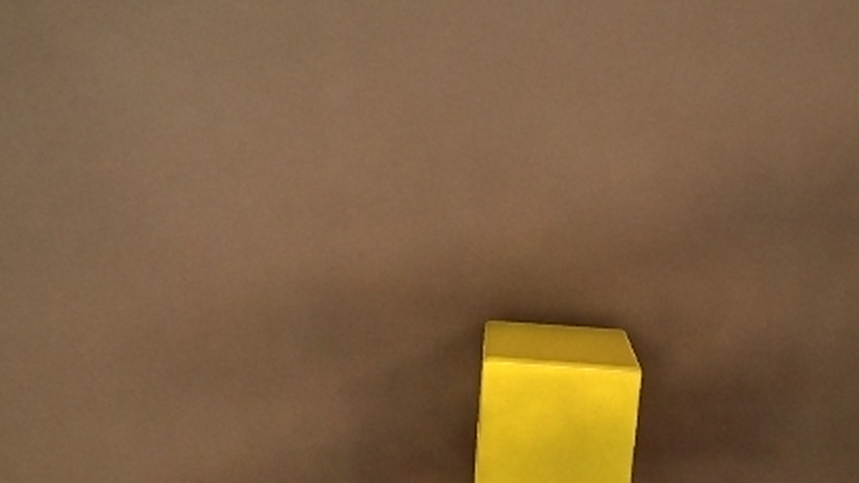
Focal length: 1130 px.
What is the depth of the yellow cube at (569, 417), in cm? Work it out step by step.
Physical span ≈ 4.9 cm
Opposite edges: (479, 411), (637, 423)
Apparent span = sqrt((637 - 479)^2 + (423 - 411)^2) = 158 px
Depth = focal length * physical span / apparent span = 1130 * 4.9 / 158 = 35.0 cm
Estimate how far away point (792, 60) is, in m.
0.375
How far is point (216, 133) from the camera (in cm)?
38.1
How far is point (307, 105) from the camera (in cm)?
37.9
